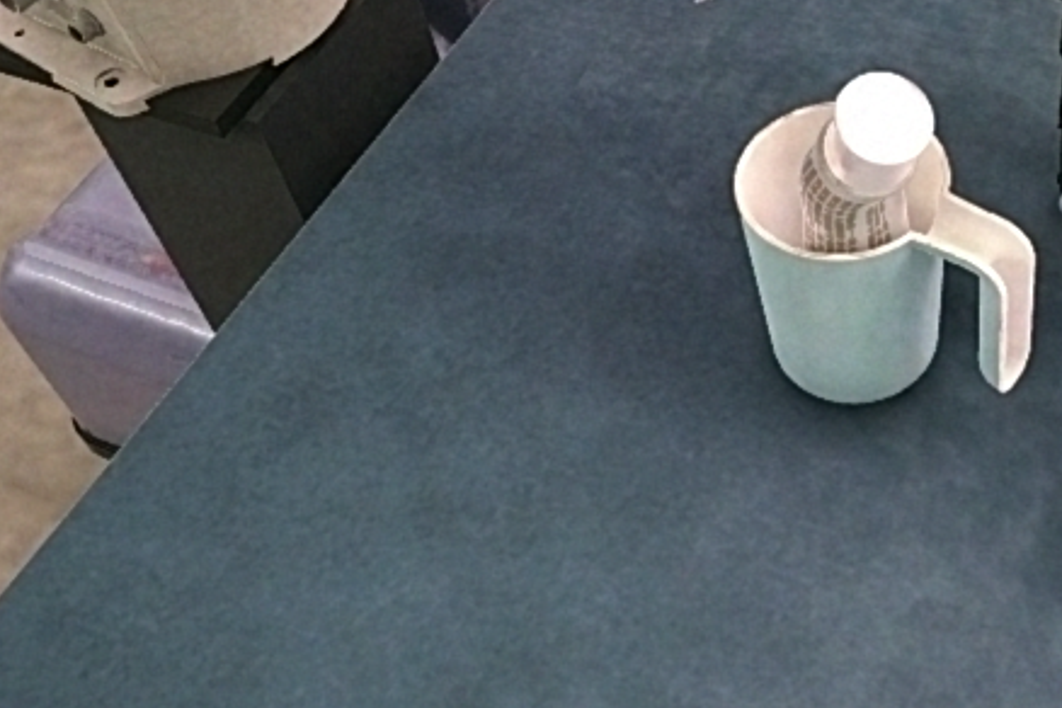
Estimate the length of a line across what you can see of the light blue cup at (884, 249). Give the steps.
Actual span ~ 10.0 cm
Edges: (752, 259), (1027, 239)
Apparent span = sqrt((1027 - 752)**2 + (259 - 239)**2) = 276 px
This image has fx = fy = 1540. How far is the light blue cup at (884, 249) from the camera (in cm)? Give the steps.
Distance from the camera = focal length * actual span / apparent span = 1540 * 10.0 / 276 = 55.8 cm
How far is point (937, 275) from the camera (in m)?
0.58
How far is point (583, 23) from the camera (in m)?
0.80
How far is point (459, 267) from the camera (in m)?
0.70
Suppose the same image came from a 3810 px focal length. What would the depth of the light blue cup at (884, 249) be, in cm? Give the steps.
Distance from the camera = focal length * actual span / apparent span = 3810 * 10.0 / 276 = 138.0 cm
